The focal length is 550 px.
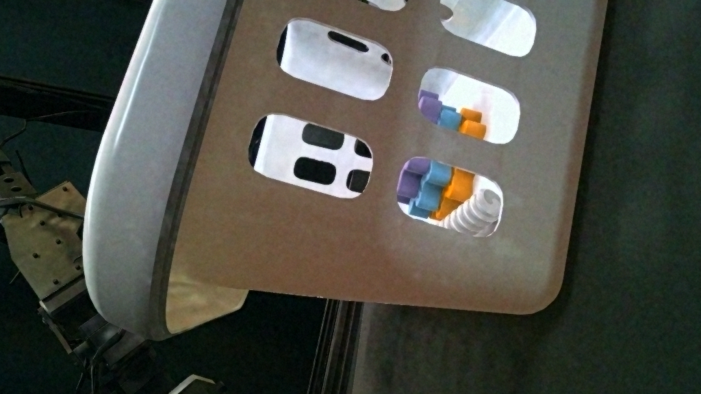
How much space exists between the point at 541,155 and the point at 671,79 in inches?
1.35

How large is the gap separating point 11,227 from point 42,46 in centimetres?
54.6

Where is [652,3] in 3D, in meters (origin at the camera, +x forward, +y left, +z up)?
(0.142, -0.078, 0.050)

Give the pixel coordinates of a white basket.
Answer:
(193, 137)

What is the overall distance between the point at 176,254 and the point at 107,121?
551 mm

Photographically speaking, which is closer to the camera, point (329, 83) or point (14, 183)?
point (329, 83)

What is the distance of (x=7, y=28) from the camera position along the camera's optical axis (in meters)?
0.851

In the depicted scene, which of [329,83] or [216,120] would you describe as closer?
[216,120]

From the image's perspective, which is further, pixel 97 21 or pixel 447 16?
pixel 97 21

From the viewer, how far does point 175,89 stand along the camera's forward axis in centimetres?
11.0

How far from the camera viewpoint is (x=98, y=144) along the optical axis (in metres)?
0.846

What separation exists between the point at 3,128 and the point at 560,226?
2.805ft

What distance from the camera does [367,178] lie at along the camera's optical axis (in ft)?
1.841

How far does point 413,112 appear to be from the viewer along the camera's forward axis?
0.138 metres

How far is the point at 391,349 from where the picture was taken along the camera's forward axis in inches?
13.60

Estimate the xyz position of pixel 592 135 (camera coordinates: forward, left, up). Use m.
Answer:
(0.156, -0.068, 0.017)

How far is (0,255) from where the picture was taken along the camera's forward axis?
0.698 metres

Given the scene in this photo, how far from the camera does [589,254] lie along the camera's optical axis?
141 mm
